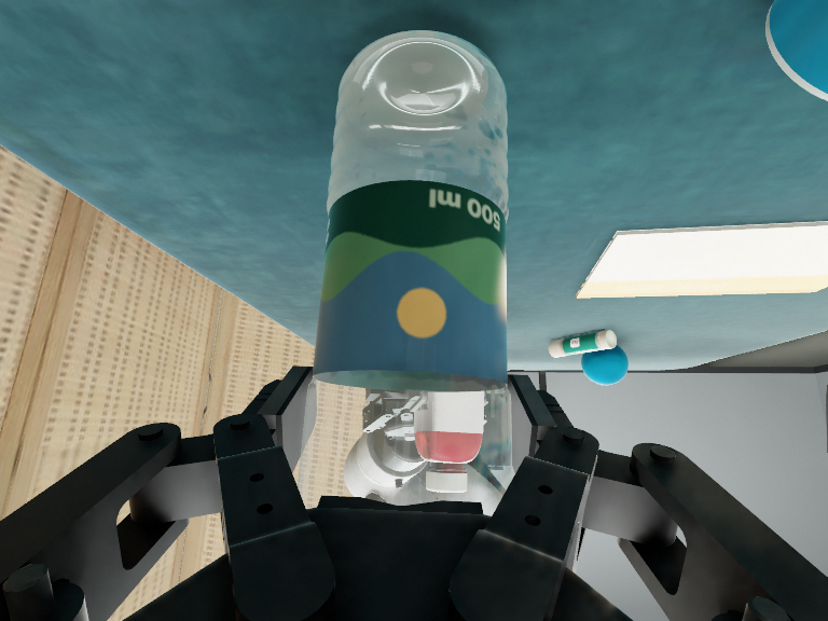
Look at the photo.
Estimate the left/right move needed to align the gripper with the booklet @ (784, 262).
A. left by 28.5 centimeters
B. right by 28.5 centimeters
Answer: B
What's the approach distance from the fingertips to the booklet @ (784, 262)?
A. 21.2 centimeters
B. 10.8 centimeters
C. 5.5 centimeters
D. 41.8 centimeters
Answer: A
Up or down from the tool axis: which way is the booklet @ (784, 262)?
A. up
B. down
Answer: A
